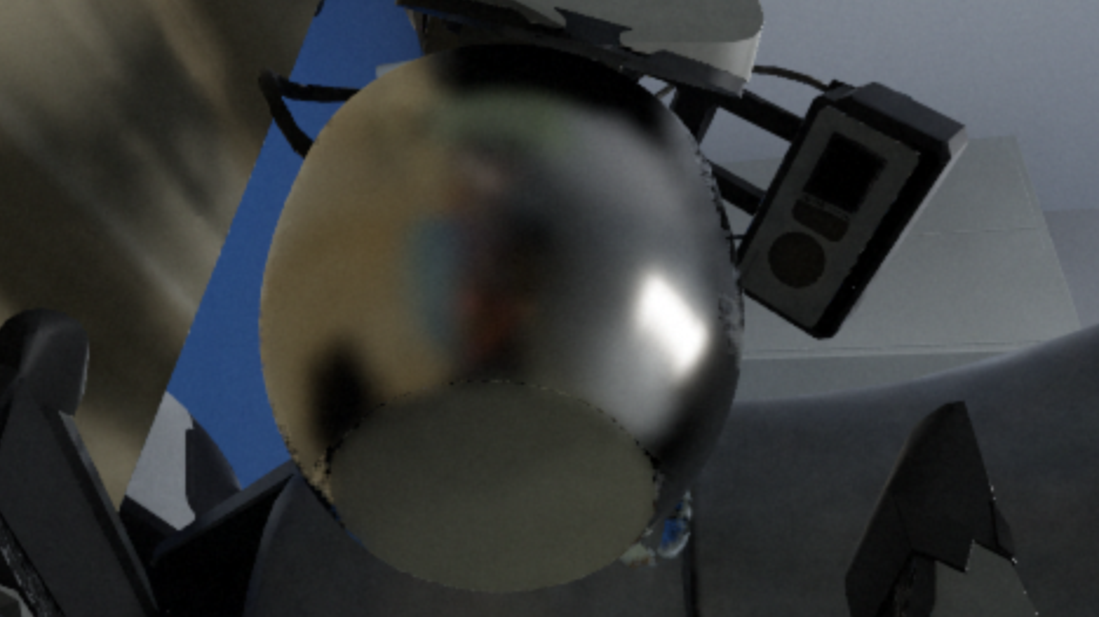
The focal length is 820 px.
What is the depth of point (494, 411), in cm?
10.0
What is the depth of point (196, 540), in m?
0.635
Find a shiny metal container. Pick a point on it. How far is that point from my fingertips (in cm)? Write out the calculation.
Where the fingertips would meet: at (505, 386), depth ≈ 13.3 cm
Shiny metal container: at (576, 287), depth ≈ 10.0 cm
Ahead = object depth − fingertip depth = 10.0 − 13.3 = -3.3 cm
Right of the fingertips ≈ 0.9 cm
Down from the fingertips ≈ -1.3 cm
Straight-line distance = √(ahead² + right² + down²) = √((-3.3)² + 0.9² + (-1.3)²) = 3.7 cm
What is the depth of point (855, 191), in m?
0.244
